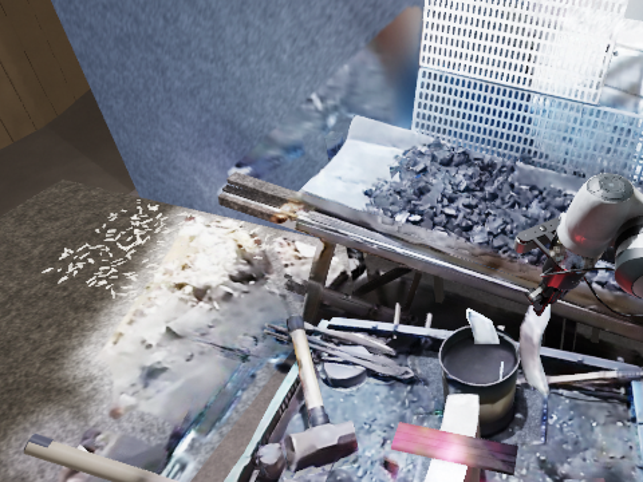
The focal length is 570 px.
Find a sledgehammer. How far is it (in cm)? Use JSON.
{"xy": [330, 449], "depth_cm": 141.0}
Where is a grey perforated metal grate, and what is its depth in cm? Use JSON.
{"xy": [632, 150], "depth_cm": 175.8}
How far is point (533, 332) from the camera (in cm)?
121.1
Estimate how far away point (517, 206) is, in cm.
180.2
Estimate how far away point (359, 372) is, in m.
1.617
